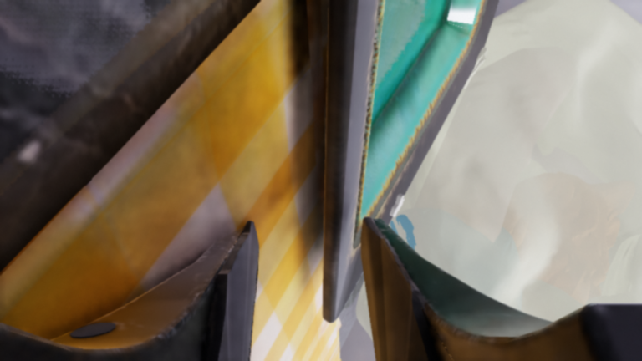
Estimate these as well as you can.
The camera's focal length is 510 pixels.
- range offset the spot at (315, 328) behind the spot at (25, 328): 8.3 inches
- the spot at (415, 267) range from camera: 4.0 inches
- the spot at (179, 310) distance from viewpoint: 3.2 inches
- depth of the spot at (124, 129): 3.6 inches
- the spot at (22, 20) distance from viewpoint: 2.6 inches
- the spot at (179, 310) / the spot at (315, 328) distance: 8.5 inches
